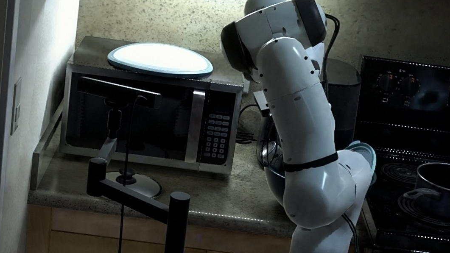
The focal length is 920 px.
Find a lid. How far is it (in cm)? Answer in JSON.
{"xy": [167, 65], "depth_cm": 249.2}
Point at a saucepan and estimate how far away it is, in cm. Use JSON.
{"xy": [434, 196], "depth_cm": 227.0}
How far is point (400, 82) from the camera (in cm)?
272.1
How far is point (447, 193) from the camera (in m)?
2.30
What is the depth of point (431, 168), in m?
2.46
